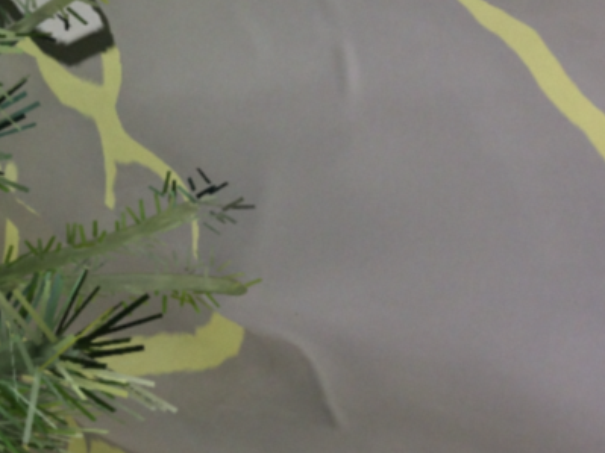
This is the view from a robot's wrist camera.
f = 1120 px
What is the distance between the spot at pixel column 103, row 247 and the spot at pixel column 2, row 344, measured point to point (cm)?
approx 7.7 cm
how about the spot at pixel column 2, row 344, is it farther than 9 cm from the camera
yes
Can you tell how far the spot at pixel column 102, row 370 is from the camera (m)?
The camera is 0.196 m from the spot at pixel column 102, row 370.
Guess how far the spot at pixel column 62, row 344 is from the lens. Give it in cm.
19.9 cm.
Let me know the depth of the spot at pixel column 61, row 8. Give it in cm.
Close to 25.2 cm.
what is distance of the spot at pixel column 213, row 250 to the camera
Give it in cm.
Somewhere near 28.9 cm.
